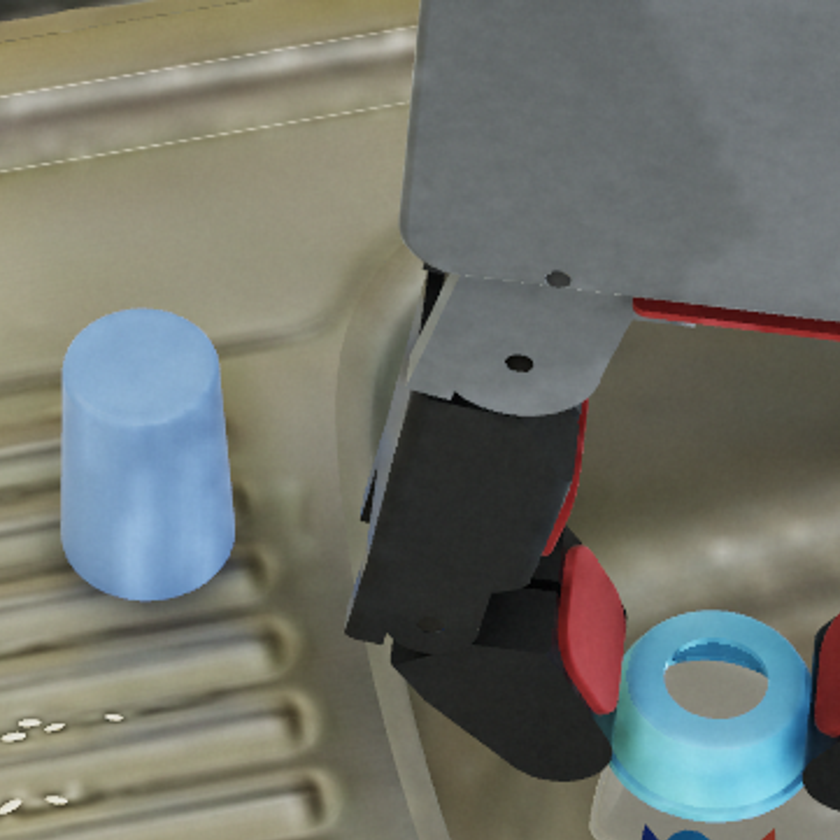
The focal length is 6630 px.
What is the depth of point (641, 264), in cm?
134.0
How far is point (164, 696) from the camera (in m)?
1.576
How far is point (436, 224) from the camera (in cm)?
133.8
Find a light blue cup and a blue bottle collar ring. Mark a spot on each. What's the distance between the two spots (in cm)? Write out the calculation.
Light blue cup: pixel (168, 443), depth ≈ 154.6 cm
Blue bottle collar ring: pixel (722, 764), depth ≈ 148.0 cm
Gap across the image ≈ 14.4 cm
Depth gap = 154.6 - 148.0 = 6.6 cm
Distance = sqrt(gap across the image^2 + depth gap^2) = sqrt(14.4^2 + 6.6^2) = 15.8 cm
